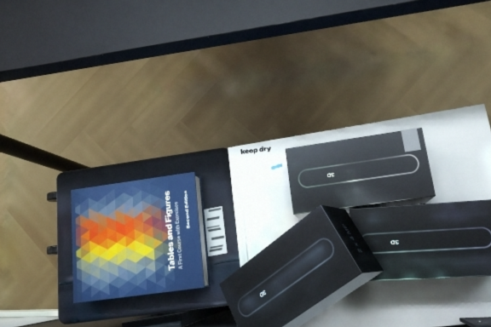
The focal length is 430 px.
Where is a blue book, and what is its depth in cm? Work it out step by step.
Position in the image: (142, 252)
Edges: (72, 245), (205, 229)
Span in pixels = sqrt((205 - 72)^2 + (245 - 229)^2) = 134 px
Real span: about 24.1 cm
Depth = focal length * real span / span in pixels = 430 * 24.1 / 134 = 77.3 cm
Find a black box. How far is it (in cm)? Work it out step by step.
Position in the image: (391, 232)
Edges: (427, 203), (432, 278)
Span in pixels = sqrt((432 - 427)^2 + (278 - 203)^2) = 75 px
Real span: about 10.0 cm
Depth = focal length * real span / span in pixels = 430 * 10.0 / 75 = 57.3 cm
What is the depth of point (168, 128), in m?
1.376
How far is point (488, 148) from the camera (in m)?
0.671
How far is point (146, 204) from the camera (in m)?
0.775
